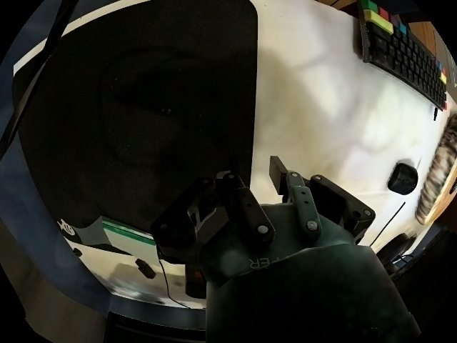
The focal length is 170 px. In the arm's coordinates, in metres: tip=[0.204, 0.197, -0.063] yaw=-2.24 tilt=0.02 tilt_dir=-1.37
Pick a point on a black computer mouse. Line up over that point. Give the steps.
Black computer mouse: pixel (401, 180)
Spot straight below the gripper: (248, 153)
Error right in the image ≈ 0.304 m
Error up in the image ≈ -0.038 m
Image right, in the arm's axes = (cos(yaw), sin(yaw)) = (cos(-2.24), sin(-2.24)) = (-0.620, -0.784)
Image up, in the arm's axes = (-sin(yaw), cos(yaw)) = (0.784, -0.620)
Move = error right · image right + error up · image up = 0.304 · (-0.620, -0.784) + (-0.038) · (0.784, -0.620) = (-0.218, -0.215) m
Target = tip + move = (0.204, 0.197) + (-0.218, -0.215) = (-0.014, -0.018) m
Length of the move = √((-0.218)² + (-0.215)²) = 0.306 m
Lined up before the move (within 0.02 m)? 0.306 ≥ 0.02, so no
